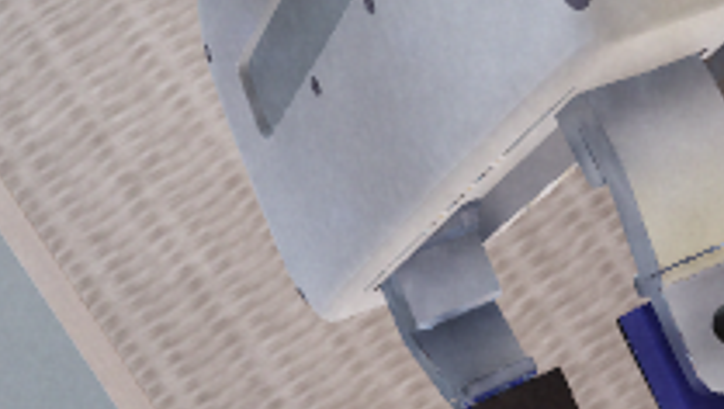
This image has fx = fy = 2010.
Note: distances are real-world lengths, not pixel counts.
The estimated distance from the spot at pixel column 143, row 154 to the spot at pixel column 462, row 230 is 100.2 centimeters.
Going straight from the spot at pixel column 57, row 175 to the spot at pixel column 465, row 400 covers 102.1 centimeters.
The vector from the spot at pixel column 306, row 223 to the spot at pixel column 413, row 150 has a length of 7.8 centimeters.
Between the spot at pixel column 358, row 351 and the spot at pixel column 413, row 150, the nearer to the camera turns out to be the spot at pixel column 413, row 150.
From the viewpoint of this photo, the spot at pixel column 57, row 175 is 139.0 centimeters away.
